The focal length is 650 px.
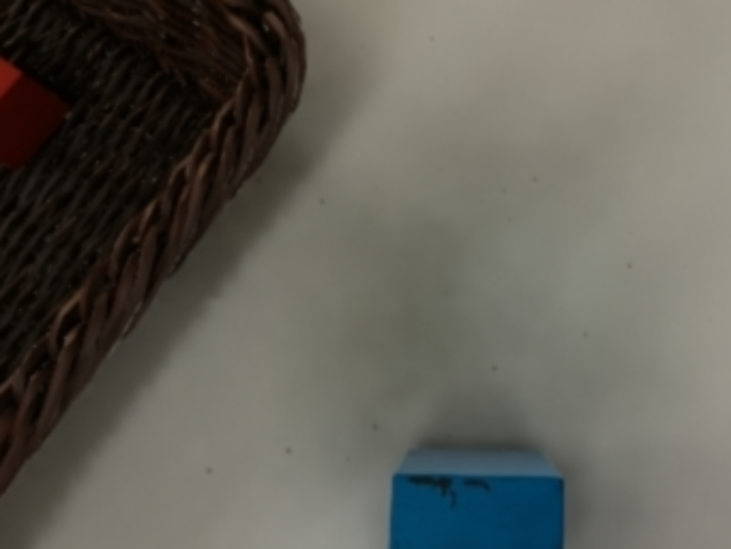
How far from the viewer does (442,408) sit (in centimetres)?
24.0

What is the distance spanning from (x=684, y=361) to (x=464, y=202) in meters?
0.103

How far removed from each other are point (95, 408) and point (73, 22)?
14.5 centimetres

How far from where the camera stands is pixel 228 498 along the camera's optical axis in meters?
0.248

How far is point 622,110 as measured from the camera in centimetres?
24.3

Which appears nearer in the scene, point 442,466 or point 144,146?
point 442,466

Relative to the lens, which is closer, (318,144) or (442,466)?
(442,466)

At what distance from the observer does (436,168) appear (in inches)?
9.91

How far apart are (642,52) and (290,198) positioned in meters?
0.152

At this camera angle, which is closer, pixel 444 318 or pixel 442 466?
pixel 442 466

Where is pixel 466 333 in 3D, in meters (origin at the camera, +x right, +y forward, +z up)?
(0.039, 0.242, -0.022)

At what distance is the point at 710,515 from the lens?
22.1 centimetres

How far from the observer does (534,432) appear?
0.234 meters

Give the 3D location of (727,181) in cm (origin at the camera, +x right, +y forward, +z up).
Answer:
(14.2, 23.4, 3.7)

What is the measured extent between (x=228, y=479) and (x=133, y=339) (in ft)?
0.204

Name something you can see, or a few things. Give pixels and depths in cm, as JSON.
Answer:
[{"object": "dark brown woven basket", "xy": [185, 206], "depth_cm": 18.9}]

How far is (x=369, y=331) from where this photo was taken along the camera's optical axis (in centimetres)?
24.8

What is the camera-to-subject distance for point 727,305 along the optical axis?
0.749 feet
